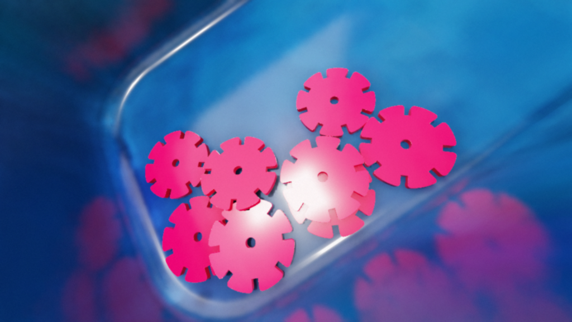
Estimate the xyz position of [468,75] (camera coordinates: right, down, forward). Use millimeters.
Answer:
(72, -34, 75)

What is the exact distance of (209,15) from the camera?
0.352ft

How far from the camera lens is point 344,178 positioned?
2.72 inches

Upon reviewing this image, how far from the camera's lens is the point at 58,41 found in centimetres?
8.3

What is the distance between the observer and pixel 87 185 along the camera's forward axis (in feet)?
0.255

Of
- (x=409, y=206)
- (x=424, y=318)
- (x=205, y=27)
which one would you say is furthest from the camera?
(x=205, y=27)

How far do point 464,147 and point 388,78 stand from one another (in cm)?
3.9

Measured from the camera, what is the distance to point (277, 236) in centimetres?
7.0

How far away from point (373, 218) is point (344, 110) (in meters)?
0.043

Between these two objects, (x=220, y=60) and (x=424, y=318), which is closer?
(x=424, y=318)

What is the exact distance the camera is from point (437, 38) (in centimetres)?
8.1

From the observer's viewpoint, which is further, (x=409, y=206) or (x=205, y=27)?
(x=205, y=27)

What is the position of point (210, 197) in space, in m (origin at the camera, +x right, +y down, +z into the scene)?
(-0.032, 0.015, 0.082)

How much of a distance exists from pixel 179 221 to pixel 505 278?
0.306ft

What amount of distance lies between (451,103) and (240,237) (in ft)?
0.313

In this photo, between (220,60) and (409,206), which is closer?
(409,206)

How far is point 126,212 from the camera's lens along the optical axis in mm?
83

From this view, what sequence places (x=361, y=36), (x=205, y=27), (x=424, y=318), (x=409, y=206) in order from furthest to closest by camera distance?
1. (x=205, y=27)
2. (x=361, y=36)
3. (x=409, y=206)
4. (x=424, y=318)

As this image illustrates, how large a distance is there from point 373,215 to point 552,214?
0.040 m

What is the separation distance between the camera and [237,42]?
0.336 feet

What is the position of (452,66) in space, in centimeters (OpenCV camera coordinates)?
(6.7, -3.8, 7.7)

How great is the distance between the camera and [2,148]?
6.3cm
